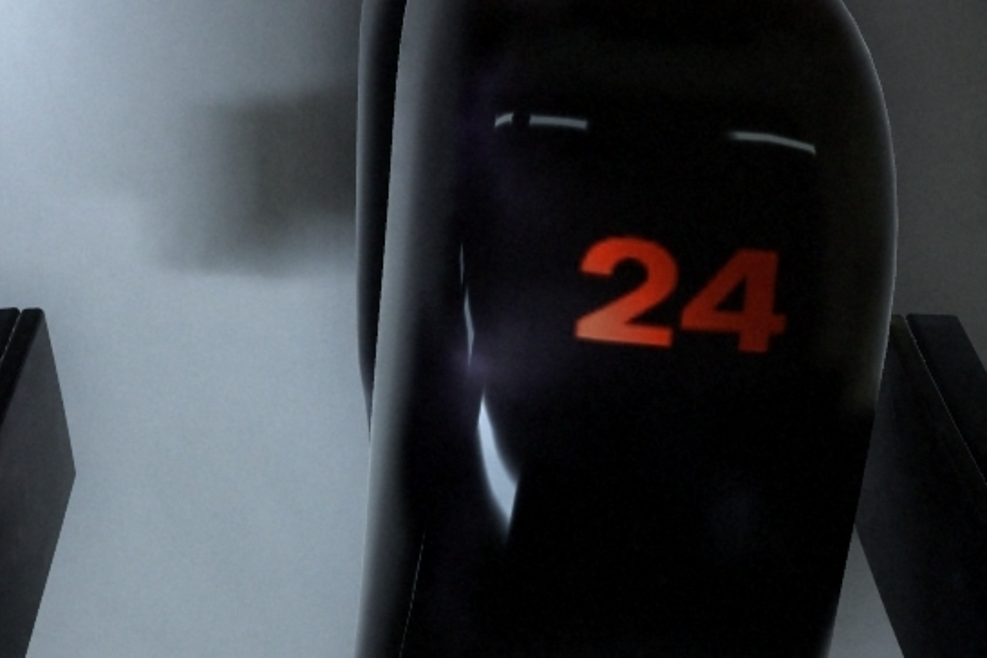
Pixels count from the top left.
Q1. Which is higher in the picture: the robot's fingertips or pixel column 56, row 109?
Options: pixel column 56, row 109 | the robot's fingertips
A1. pixel column 56, row 109

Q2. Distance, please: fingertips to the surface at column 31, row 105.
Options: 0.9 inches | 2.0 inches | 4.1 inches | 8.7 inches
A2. 2.0 inches

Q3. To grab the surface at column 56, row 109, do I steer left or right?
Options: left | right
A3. left

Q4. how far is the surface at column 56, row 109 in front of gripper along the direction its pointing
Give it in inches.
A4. 0.7 inches.

